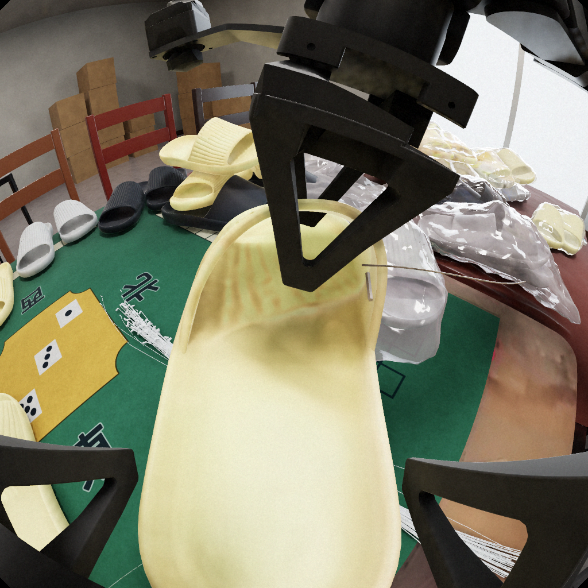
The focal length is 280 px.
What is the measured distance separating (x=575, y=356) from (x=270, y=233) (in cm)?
44.2

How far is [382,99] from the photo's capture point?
13.7 cm

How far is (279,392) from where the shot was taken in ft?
0.360

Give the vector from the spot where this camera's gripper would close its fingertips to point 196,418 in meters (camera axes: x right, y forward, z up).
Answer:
(-0.028, 0.017, 0.015)

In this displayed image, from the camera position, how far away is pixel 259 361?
121 mm

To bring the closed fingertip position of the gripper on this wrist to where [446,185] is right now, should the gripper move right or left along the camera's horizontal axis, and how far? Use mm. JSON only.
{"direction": "right", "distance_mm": 57}

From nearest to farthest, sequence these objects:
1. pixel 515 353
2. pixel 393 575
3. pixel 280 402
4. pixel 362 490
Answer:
pixel 393 575
pixel 362 490
pixel 280 402
pixel 515 353

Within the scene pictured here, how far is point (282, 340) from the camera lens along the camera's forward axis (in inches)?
5.09

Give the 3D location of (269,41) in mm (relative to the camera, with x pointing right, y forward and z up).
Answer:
(-11, 91, 114)

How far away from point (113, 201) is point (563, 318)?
881mm

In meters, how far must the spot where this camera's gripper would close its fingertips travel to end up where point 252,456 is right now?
0.011

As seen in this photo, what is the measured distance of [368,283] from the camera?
9.8 cm

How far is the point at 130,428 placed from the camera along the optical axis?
0.215m

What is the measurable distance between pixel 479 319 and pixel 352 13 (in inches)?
14.10

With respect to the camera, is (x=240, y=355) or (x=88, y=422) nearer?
(x=240, y=355)

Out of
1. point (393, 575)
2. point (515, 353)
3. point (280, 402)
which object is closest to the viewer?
point (393, 575)

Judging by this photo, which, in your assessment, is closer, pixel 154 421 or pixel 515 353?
pixel 154 421

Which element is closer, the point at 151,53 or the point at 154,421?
the point at 151,53

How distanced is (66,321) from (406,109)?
451mm

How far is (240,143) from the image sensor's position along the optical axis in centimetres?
46.2

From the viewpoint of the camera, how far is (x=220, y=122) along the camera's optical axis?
1.383 ft

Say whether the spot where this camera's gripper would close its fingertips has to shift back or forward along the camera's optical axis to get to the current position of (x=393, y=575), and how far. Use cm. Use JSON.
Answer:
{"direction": "back", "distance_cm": 3.3}

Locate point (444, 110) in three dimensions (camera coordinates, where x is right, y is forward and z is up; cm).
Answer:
(4.6, 6.4, 5.6)

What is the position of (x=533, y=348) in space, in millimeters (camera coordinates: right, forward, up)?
(315, 271, -72)

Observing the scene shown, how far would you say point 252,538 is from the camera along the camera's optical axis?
0.068 m

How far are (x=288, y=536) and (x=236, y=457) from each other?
0.115ft

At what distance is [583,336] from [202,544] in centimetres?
55.2
